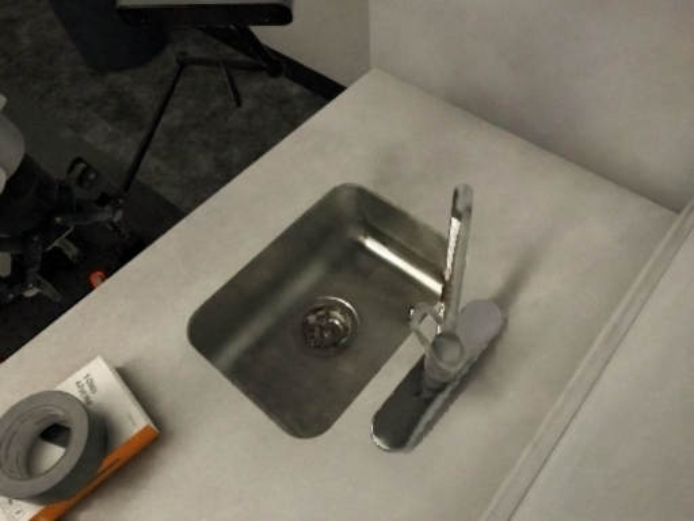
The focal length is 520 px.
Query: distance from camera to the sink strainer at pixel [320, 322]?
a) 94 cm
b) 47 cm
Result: a) 94 cm
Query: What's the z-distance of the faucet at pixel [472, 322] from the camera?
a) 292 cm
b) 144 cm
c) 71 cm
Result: c) 71 cm
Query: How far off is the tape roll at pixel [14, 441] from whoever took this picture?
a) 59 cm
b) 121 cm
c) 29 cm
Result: a) 59 cm
